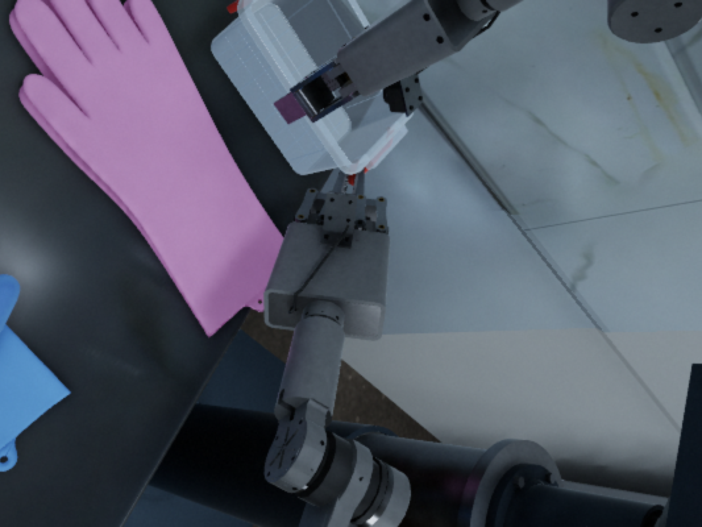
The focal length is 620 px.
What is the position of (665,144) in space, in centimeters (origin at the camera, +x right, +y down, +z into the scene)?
(36.9, -14.0, 71.6)

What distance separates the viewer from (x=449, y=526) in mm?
559

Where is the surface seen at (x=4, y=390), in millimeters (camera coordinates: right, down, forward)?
(-261, 96, 470)

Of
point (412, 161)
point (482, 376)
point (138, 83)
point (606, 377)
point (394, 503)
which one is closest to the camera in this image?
point (394, 503)

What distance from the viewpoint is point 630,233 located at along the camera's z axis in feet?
2.823

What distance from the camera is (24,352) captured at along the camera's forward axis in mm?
479

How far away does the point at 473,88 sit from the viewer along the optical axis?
76.9 cm

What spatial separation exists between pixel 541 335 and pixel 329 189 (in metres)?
0.508

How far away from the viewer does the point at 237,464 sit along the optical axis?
820mm

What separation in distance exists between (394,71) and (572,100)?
366 millimetres

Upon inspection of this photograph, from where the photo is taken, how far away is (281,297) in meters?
0.490

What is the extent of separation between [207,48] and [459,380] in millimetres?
1142

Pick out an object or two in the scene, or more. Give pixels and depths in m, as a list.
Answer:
- pink silicone glove (46, 125): 0.507 m

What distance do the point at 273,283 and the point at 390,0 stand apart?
406 millimetres

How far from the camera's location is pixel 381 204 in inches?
23.37

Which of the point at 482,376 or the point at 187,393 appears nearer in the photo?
the point at 187,393

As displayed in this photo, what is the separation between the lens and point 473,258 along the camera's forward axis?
109.5 cm

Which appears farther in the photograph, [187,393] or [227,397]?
[227,397]
